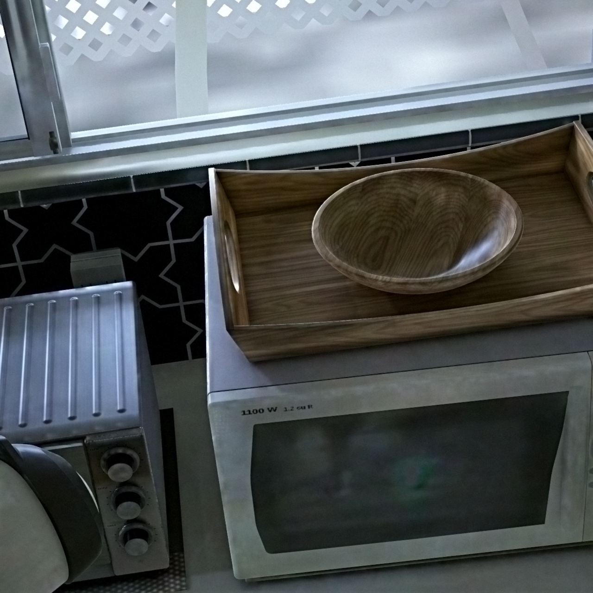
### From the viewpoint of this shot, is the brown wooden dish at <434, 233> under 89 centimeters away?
No

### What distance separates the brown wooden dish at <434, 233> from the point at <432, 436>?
The distance is about 29 centimeters.

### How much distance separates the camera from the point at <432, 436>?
Depth: 155 centimeters.

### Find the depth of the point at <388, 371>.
It's roughly 153 centimeters from the lens.

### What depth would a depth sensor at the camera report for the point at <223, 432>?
It's 153 centimeters away.

